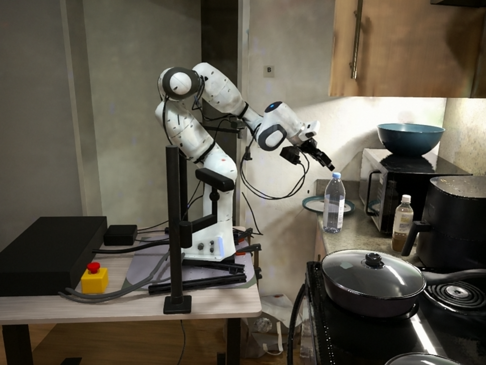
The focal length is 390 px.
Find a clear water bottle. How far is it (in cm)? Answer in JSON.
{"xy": [335, 202], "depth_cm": 158.5}
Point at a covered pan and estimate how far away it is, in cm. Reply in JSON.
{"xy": [388, 274], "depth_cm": 99.7}
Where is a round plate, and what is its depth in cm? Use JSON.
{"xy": [316, 207], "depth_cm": 194.4}
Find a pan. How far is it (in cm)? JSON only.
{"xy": [373, 306], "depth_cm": 95.0}
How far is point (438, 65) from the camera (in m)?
1.067
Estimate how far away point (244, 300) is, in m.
1.266
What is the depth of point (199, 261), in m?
1.432
